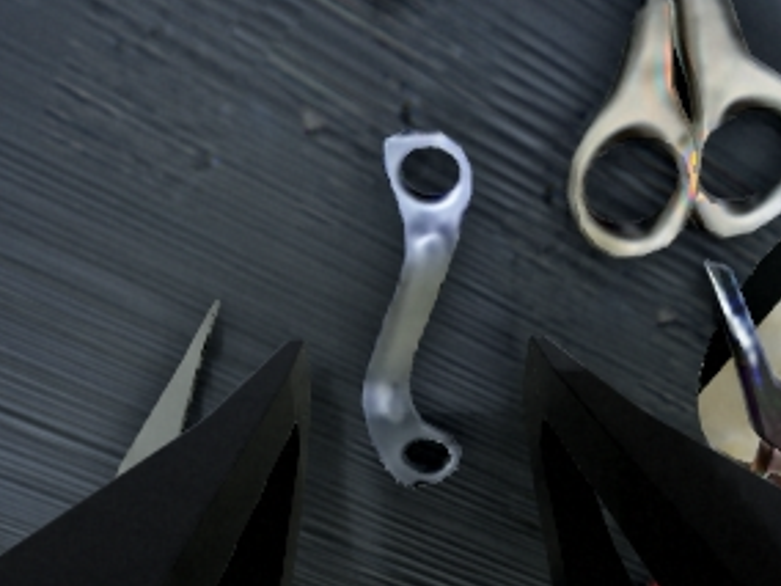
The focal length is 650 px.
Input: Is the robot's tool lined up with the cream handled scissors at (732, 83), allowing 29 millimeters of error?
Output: no
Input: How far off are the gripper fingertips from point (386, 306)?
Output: 0.7 inches
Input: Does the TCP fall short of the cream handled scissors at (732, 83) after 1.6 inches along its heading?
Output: no
